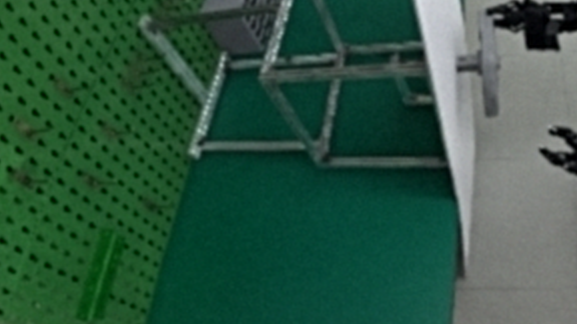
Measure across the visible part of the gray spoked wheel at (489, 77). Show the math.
Actual size ≈ 28.1 cm
Edge pixels: (485, 8), (492, 117)
Size in the image = √((492 - 485)² + (117 - 8)²) = 109 px
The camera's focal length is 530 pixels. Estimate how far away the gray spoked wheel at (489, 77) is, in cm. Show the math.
Depth = focal length · actual size / size in the image = 530 · 28.1 / 109 = 136.6 cm
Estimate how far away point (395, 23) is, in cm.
178.3
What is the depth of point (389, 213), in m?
1.39
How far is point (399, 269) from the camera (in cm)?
128.6
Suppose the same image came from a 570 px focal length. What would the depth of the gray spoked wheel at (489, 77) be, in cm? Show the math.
Depth = focal length · actual size / size in the image = 570 · 28.1 / 109 = 146.9 cm
